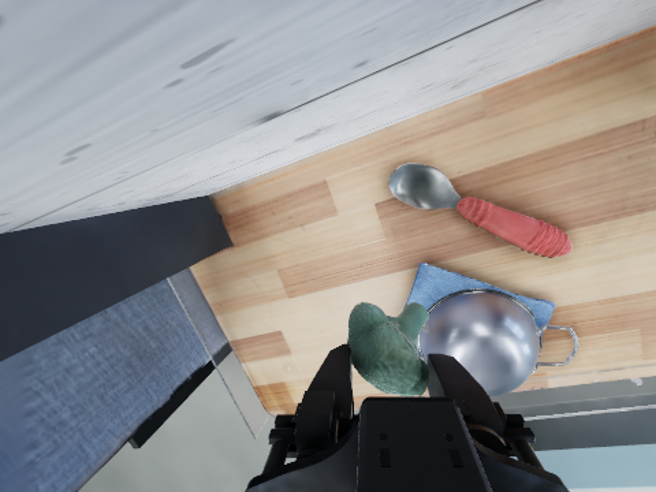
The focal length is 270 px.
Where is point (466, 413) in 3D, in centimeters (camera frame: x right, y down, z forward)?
(5.3, 6.4, 9.2)

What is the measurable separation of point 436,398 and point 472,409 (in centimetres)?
3.4

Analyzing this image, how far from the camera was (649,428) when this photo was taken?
343 mm

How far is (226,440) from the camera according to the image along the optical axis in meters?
1.263

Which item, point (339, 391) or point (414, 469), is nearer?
point (414, 469)

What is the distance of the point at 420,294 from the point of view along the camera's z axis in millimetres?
206

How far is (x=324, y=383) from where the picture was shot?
119 mm

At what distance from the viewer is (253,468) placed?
4.173 ft

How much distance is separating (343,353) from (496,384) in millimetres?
129

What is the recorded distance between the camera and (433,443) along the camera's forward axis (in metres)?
0.061

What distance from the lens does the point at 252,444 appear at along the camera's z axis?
4.003 ft

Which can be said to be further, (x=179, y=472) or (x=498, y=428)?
(x=179, y=472)

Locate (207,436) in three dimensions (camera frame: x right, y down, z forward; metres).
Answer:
(-0.504, 0.859, 1.292)

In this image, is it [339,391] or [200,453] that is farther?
[200,453]

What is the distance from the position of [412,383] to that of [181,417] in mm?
1516

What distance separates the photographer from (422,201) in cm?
19.0

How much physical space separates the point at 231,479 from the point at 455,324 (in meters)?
1.653
